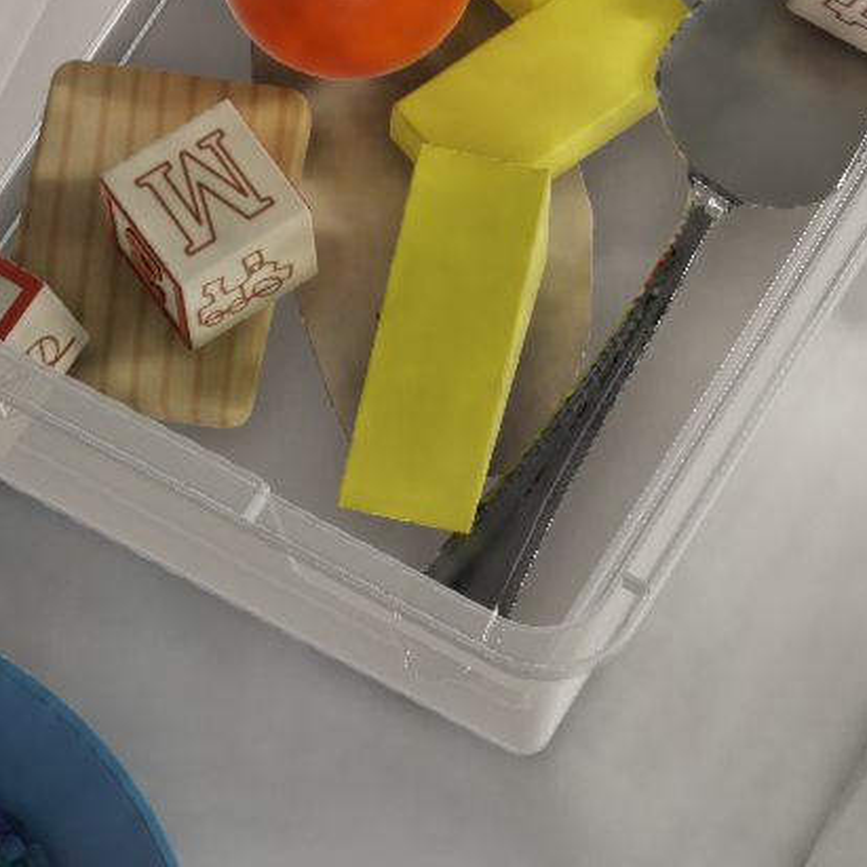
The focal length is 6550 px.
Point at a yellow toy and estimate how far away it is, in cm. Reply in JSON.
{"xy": [416, 397], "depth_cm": 125.5}
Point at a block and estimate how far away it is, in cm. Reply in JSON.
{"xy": [230, 203], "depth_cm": 125.0}
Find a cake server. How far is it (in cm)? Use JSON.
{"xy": [730, 108], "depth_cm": 129.1}
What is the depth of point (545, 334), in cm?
128.1
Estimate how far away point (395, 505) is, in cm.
125.2
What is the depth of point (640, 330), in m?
1.268
